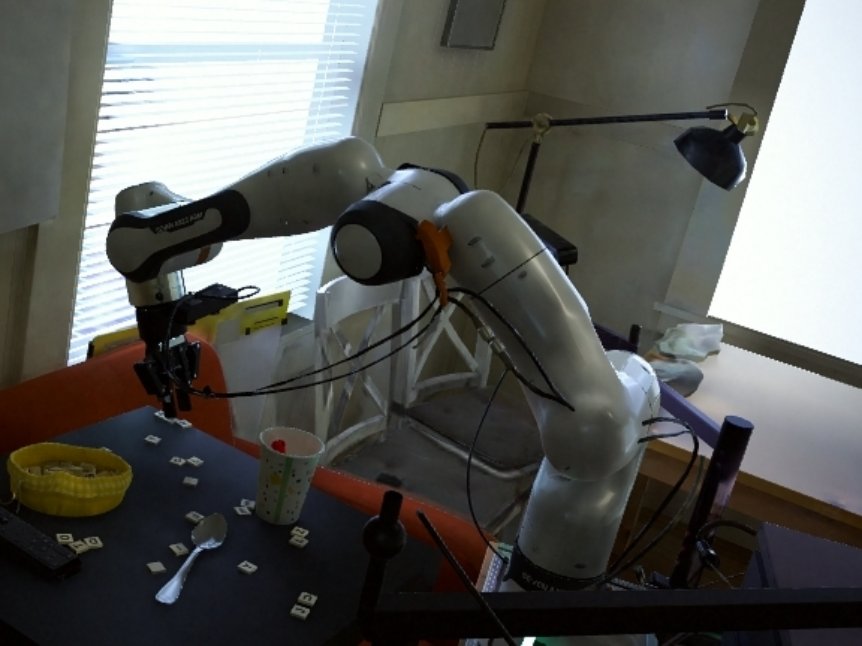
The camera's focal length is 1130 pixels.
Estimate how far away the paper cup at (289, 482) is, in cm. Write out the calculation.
True size ≈ 13.2 cm
Edge pixels: (288, 524), (292, 427)
Apparent size = √((292 − 288)² + (524 − 427)²) = 97 px
Distance from the camera = focal length × true size / apparent size = 1130 × 13.2 / 97 = 153.8 cm
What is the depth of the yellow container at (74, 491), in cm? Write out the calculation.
True size ≈ 15.0 cm
Edge pixels: (10, 475), (128, 485)
Apparent size = √((128 − 10)² + (485 − 475)²) = 118 px
Distance from the camera = focal length × true size / apparent size = 1130 × 15.0 / 118 = 143.6 cm
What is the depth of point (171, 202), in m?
1.625
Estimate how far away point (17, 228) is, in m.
1.760
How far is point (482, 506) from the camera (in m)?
2.600
